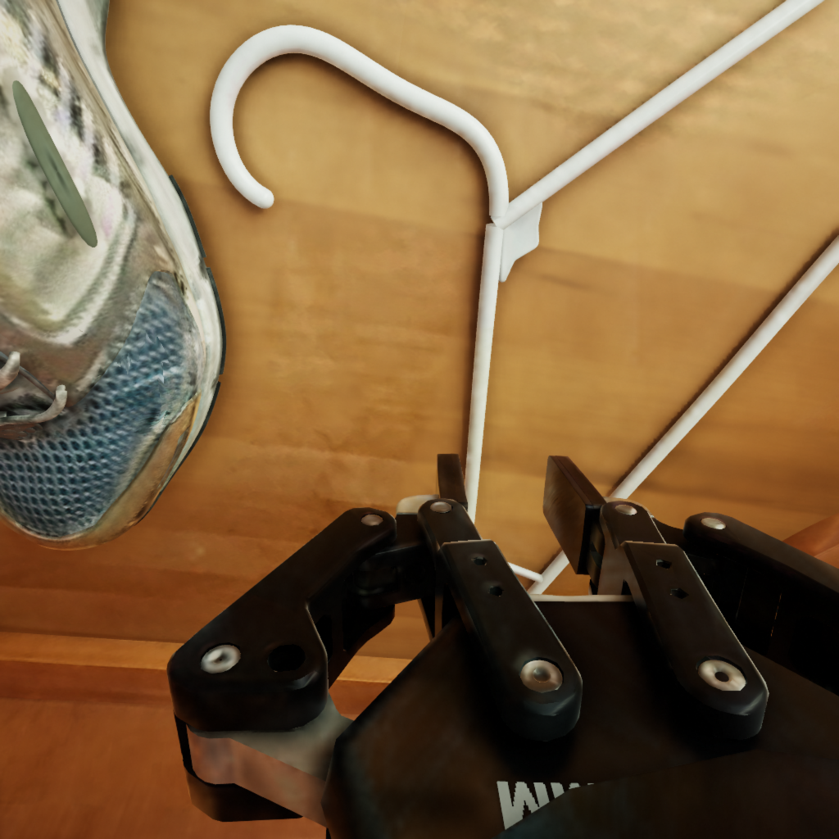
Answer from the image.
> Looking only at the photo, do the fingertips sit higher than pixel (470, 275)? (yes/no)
No.
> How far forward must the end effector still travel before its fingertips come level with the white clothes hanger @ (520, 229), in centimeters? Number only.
4.6
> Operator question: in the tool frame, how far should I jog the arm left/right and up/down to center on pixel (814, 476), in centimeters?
18.3 to the right; 3.7 down
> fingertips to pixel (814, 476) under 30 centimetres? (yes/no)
Yes.
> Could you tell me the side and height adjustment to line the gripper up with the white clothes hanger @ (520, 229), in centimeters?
1.2 to the right; 8.3 up
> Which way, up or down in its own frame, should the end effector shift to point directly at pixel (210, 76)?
up
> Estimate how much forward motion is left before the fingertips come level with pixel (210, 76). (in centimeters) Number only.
3.9
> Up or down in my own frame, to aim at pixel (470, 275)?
up
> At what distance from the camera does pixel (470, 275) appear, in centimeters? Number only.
20.5
